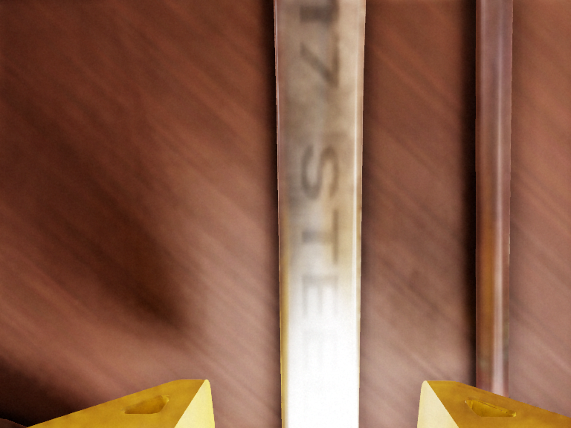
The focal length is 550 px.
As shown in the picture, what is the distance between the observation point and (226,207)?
0.319ft

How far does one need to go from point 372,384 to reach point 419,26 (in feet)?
0.210

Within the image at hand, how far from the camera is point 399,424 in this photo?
10.4 centimetres

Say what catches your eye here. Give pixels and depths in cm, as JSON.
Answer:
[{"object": "spanner", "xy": [320, 261], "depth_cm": 9.1}, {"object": "thin dark bar", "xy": [492, 232], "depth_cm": 9.0}]

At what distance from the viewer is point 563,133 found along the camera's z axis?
0.092m

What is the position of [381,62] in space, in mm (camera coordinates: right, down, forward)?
(16, -25, 91)

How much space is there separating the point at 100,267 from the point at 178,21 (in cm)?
4.6

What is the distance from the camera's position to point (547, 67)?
9.0 cm

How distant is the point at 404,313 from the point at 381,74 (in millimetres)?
42

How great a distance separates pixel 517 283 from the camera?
98 millimetres

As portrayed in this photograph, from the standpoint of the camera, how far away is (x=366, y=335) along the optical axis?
10.1cm

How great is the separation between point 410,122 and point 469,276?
0.096 ft

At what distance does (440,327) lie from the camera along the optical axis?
0.100 metres

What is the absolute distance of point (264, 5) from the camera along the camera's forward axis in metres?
0.090

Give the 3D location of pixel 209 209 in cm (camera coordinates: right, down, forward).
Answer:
(-1.3, -0.1, 9.7)
